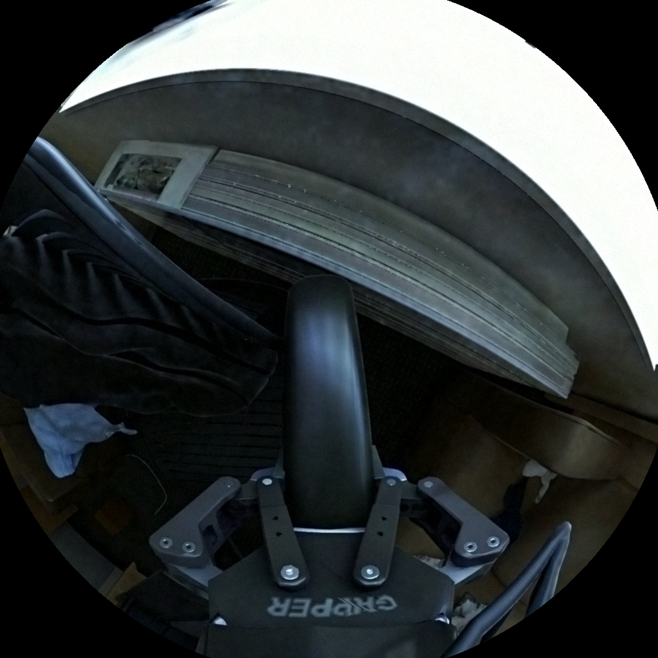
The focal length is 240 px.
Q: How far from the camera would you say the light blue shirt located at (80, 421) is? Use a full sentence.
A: The light blue shirt located at (80, 421) is at a depth of 0.218 meters.
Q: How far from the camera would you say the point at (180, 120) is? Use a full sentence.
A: The point at (180, 120) is at a depth of 0.213 meters.
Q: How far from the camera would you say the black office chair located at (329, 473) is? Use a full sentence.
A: The black office chair located at (329, 473) is at a depth of 0.109 meters.
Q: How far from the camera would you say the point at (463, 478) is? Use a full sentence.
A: The point at (463, 478) is at a depth of 0.481 meters.
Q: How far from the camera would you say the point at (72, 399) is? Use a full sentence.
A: The point at (72, 399) is at a depth of 0.212 meters.
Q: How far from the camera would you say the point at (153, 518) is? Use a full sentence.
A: The point at (153, 518) is at a depth of 0.943 meters.
